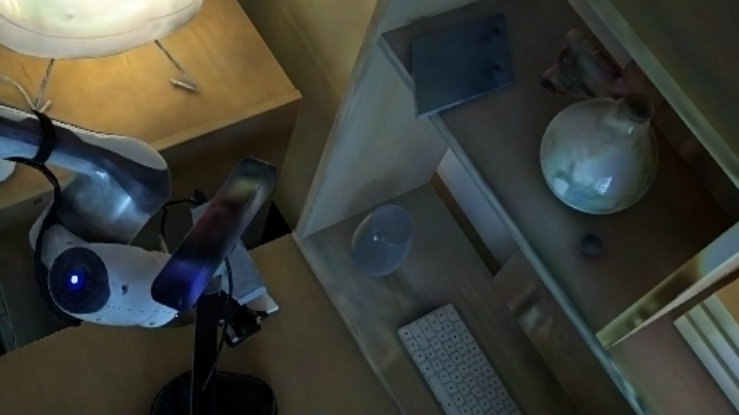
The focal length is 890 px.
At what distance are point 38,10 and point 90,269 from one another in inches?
19.32

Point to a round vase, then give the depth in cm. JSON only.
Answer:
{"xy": [616, 163], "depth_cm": 81.4}

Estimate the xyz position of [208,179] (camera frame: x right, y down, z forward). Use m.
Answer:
(-0.285, -0.049, 1.596)

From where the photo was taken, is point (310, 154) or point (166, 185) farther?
point (310, 154)

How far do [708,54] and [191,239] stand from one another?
45.7cm

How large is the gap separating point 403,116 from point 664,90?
55.0 cm

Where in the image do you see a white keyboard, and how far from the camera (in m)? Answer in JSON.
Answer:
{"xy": [474, 377], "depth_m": 1.278}

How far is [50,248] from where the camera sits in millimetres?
969

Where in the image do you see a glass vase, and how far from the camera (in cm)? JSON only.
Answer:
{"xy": [370, 242], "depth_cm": 124.6}

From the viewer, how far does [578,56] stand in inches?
32.42

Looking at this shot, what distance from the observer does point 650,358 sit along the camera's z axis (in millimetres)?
823

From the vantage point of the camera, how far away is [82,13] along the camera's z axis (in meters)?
1.26

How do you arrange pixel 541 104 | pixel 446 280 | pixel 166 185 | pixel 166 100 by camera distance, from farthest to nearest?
pixel 166 100 → pixel 446 280 → pixel 166 185 → pixel 541 104

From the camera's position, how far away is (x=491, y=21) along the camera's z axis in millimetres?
983

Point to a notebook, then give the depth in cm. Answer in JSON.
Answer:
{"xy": [455, 81], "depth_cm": 92.5}

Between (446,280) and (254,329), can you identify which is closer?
(254,329)

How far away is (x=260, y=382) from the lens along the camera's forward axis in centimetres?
119.1

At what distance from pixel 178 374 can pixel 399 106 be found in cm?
46.7

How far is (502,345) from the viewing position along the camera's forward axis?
4.344 ft

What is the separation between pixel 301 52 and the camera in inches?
68.28

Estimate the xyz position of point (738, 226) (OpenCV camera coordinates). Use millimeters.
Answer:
(261, 13, 627)
